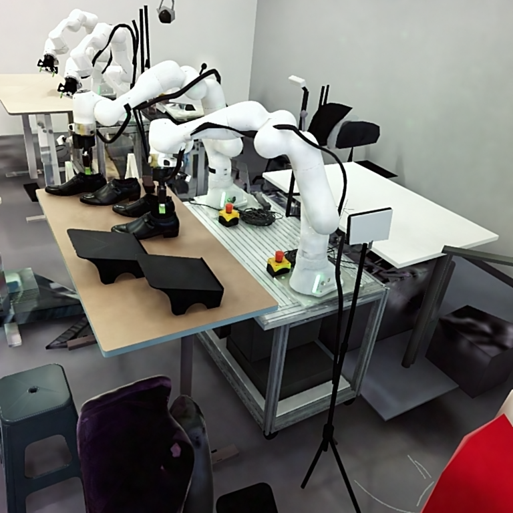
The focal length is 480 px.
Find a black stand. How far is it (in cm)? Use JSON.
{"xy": [180, 278], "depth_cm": 152.7}
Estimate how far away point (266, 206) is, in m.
2.530
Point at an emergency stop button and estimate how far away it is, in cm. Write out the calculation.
Location: (228, 214)
Edge pixels: (228, 203), (228, 226)
Span in pixels = 226 - 203 = 23 px
Actual span ≈ 11.4 cm
Depth = focal length × actual span / span in pixels = 480 × 11.4 / 23 = 237.9 cm
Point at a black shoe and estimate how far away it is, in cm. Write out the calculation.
Location: (130, 187)
Edge pixels: (80, 197), (140, 186)
Span in pixels = √((140 - 80)² + (197 - 186)²) = 61 px
Actual span ≈ 26.9 cm
Depth = focal length × actual span / span in pixels = 480 × 26.9 / 61 = 211.7 cm
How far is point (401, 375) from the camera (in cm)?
264.4
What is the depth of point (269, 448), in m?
2.160
